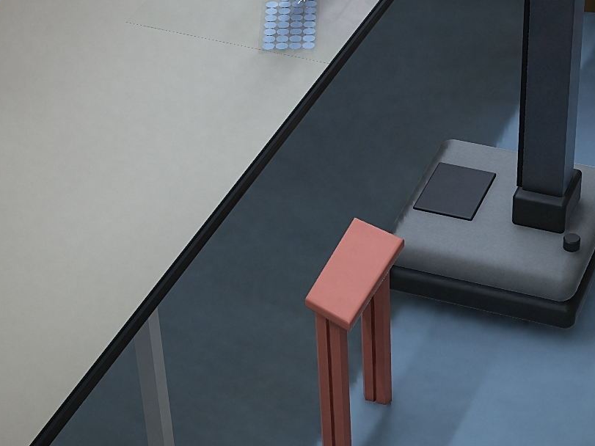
(1) Distance from the spot at pixel x=389, y=91 to the spot at pixel x=369, y=8? I need it in centimeters. A rough figure will do. Write numbers in words.
Solution: One hundred nine centimetres.
(2) Is the spot at pixel x=517, y=389 out past 190 centimetres from the camera?
Solution: Yes.
(3) distance camera the red stool @ x=349, y=281
I need it in centimeters. A rough figure will do. Write numbers in words.
Solution: Three hundred fifty-seven centimetres.
(4) What distance is there between the spot at pixel x=511, y=58 and the spot at pixel x=309, y=138? I need it in centimeters. A rough figure will do. Write numbers in words.
Solution: Seventy centimetres.
